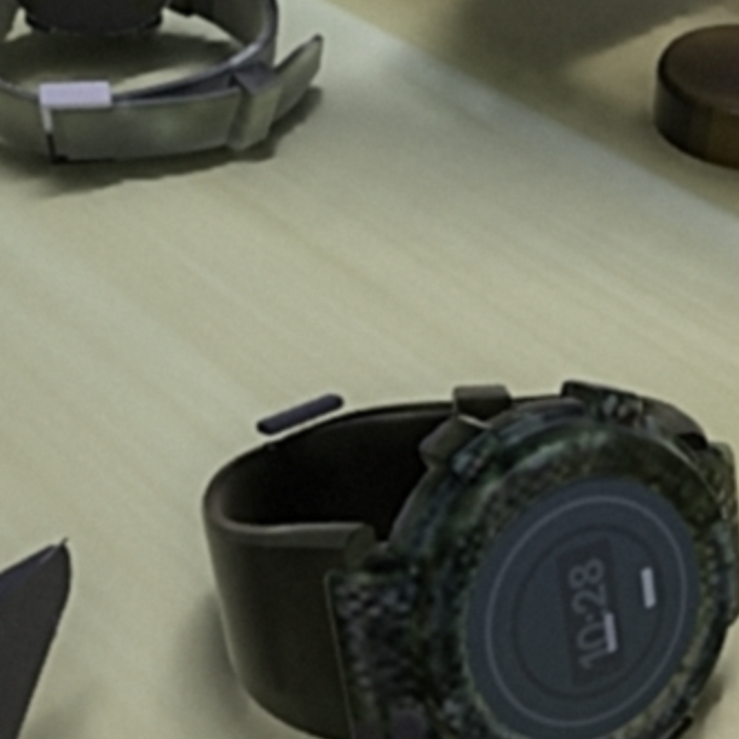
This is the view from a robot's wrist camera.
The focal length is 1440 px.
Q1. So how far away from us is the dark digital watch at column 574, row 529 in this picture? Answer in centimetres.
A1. It's roughly 17.5 cm from the lens.

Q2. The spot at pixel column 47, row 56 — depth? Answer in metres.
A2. Looks like 0.358 m.

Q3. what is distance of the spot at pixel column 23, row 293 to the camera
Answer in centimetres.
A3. The spot at pixel column 23, row 293 sits about 28.1 cm away.

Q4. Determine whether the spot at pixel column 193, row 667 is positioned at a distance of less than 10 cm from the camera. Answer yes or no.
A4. no

